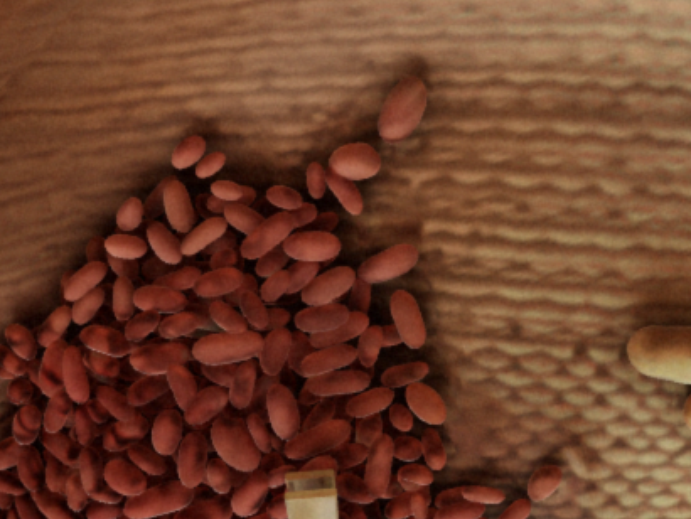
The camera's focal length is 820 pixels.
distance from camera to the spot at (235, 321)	9 inches
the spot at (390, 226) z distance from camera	10 inches
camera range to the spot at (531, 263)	9 inches
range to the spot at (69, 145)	9 inches
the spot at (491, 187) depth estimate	9 inches
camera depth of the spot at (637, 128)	9 inches
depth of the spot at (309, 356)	10 inches
